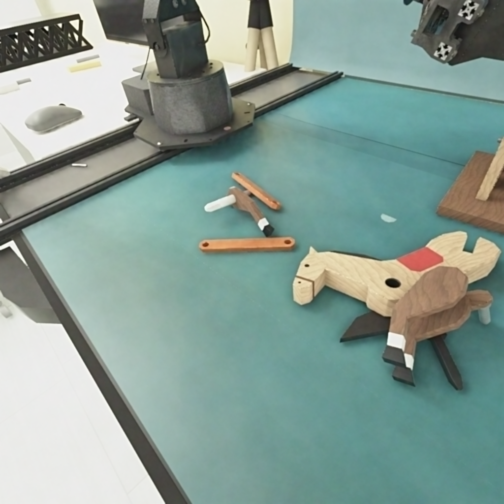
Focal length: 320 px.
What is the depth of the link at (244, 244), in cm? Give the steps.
True span ≈ 10.4 cm
Opposite edges: (199, 246), (294, 243)
Span in the image = √((294 − 199)² + (246 − 243)²) = 95 px
Depth = focal length × true span ÷ span in the image = 320 × 10.4 ÷ 95 = 35.0 cm
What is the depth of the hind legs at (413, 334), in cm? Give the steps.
True span ≈ 7.5 cm
Opposite edges: (383, 360), (467, 288)
Span in the image = √((467 − 383)² + (360 − 288)²) = 111 px
Depth = focal length × true span ÷ span in the image = 320 × 7.5 ÷ 111 = 21.6 cm
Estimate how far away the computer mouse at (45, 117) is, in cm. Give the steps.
True span ≈ 10.2 cm
Opposite edges: (26, 126), (71, 107)
Span in the image = √((71 − 26)² + (126 − 107)²) = 49 px
Depth = focal length × true span ÷ span in the image = 320 × 10.2 ÷ 49 = 66.6 cm
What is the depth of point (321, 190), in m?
0.414
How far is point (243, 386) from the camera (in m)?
0.240
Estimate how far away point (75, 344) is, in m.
0.282
